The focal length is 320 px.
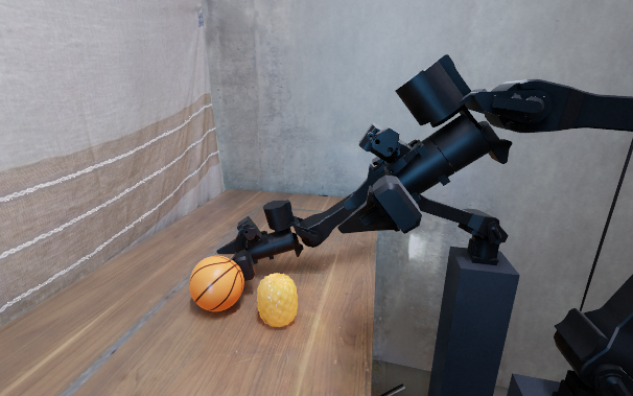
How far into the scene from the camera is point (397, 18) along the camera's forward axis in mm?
1282

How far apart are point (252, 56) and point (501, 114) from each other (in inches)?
50.81

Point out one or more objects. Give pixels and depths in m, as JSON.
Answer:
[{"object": "yellow toy fruit", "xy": [276, 293], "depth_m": 0.629}, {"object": "orange basketball", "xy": [211, 293], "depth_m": 0.634}]

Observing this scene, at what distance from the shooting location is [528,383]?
0.569 m

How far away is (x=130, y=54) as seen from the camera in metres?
0.904

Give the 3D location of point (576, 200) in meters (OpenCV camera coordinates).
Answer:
(0.984, 0.005, 1.346)

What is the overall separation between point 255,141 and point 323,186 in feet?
1.293

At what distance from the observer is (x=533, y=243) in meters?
1.421

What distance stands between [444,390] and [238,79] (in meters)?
1.437

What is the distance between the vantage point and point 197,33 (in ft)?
4.224

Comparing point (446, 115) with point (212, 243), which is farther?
point (212, 243)

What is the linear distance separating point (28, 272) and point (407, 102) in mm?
823

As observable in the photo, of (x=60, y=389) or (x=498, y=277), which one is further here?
(x=498, y=277)

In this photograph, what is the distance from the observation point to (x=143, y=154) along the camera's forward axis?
0.994 meters

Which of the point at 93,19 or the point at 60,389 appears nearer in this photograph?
the point at 60,389

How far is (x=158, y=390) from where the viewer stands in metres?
0.499

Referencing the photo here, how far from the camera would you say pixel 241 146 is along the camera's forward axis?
1.555 metres

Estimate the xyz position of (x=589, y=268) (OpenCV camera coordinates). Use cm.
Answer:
(107.3, 27.5, 140.6)
